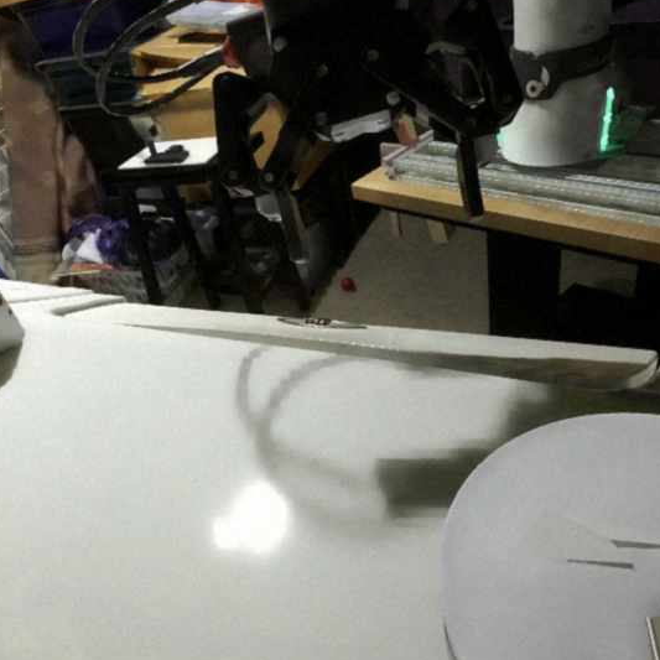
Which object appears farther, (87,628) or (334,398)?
(334,398)

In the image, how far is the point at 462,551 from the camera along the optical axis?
0.379ft

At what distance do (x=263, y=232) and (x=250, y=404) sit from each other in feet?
5.44

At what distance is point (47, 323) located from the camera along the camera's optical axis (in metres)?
0.51

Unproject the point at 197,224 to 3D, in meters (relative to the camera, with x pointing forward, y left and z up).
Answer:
(2.081, 0.499, 0.395)

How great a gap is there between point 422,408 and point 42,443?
0.26 m

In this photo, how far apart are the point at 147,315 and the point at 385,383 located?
1.032 feet

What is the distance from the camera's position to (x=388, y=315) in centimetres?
197.3

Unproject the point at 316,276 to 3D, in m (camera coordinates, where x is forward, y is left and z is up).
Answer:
(2.158, 0.054, 0.206)

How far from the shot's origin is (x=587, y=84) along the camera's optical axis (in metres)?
0.71

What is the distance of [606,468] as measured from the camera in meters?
0.12

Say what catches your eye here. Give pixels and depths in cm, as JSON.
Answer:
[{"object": "black stool", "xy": [113, 175], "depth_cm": 164.7}]

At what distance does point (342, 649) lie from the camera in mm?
235

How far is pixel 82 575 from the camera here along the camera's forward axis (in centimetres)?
28.8

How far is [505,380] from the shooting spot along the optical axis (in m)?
0.34

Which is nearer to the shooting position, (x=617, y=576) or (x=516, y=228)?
(x=617, y=576)

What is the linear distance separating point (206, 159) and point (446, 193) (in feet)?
2.89

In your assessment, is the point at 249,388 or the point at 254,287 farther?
the point at 254,287
